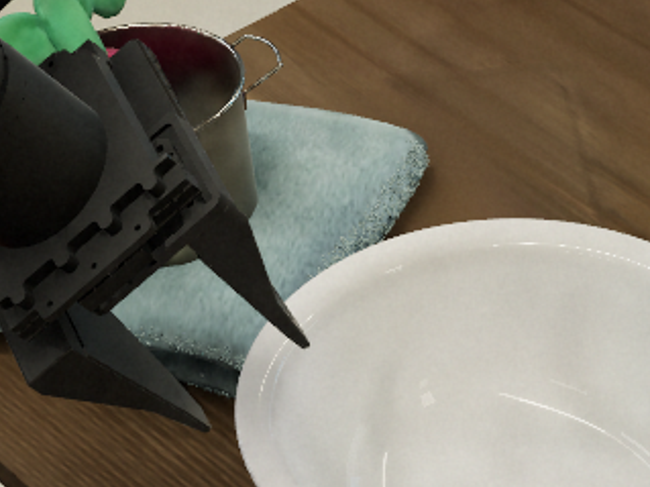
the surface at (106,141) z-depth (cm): 104
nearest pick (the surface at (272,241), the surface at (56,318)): surface at (56,318)
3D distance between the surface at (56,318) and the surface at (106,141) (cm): 6
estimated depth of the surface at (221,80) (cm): 131
